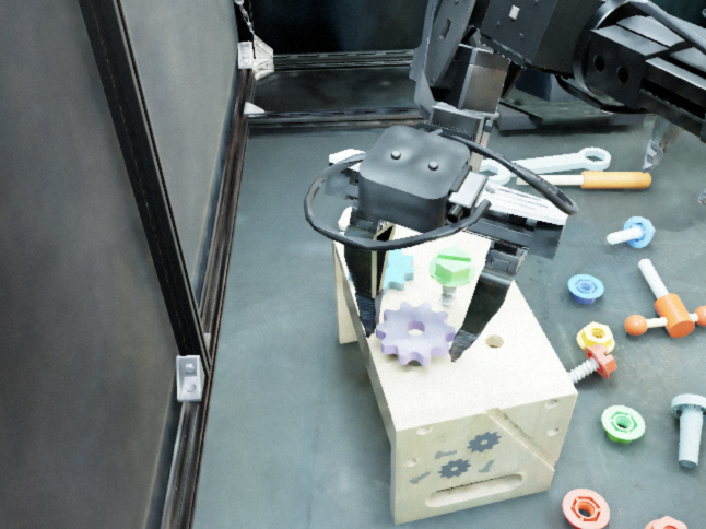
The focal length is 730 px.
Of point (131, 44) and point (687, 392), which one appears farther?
point (687, 392)

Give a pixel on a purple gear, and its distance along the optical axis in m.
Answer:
(403, 348), 0.483 m

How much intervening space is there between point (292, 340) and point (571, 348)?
263 mm

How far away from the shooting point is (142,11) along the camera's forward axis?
0.571 metres

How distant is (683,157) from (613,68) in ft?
2.143

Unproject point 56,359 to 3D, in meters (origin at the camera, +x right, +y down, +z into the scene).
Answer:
(-0.155, 0.049, 0.377)

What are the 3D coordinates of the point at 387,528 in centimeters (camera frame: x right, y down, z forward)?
(2.6, 20.2, 55.2)

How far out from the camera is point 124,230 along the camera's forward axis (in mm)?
500

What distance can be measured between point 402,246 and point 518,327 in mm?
208

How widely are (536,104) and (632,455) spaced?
49.6 cm

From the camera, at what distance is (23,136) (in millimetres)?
351

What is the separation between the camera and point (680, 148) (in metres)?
0.920

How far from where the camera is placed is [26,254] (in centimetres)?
34.8

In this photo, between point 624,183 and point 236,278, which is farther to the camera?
point 624,183

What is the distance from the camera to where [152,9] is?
0.601m

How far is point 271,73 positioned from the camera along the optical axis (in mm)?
1100

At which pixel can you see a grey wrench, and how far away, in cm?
(556, 162), 88.8 cm

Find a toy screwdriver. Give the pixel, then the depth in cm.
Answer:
(642,179), 84.5 cm

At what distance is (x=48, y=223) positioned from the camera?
0.375 metres

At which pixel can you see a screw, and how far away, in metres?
[603, 361], 0.633 metres

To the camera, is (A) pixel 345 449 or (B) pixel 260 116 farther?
(B) pixel 260 116
